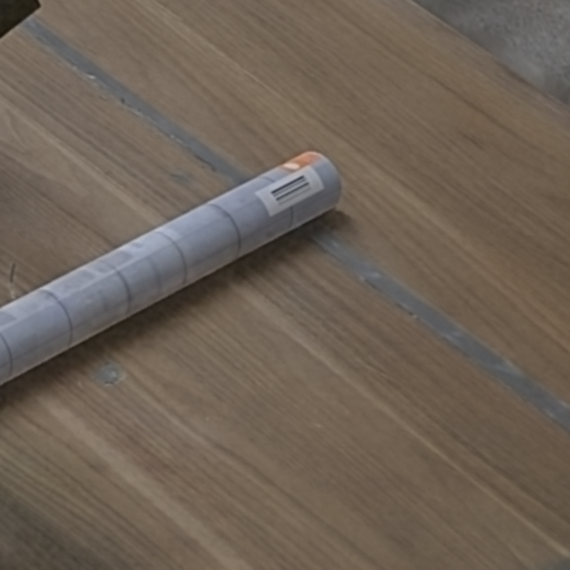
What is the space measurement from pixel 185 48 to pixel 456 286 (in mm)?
306

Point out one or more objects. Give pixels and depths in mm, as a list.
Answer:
- long cylindrical roll (149, 257): 2040 mm

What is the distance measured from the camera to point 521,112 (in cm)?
232.9

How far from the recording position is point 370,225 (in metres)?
2.18

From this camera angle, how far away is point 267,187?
2.12 meters

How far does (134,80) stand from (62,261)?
0.23 metres

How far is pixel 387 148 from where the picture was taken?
2262 millimetres

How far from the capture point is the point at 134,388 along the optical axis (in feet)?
6.53

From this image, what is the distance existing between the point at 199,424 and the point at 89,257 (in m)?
0.17

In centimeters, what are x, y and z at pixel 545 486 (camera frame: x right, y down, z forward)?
(14.7, 11.4, 197.2)

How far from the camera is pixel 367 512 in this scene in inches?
75.79

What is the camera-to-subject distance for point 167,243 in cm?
205.4

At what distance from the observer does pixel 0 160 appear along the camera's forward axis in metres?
2.17

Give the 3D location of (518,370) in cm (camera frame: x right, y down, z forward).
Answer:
(13.8, 5.1, 206.7)
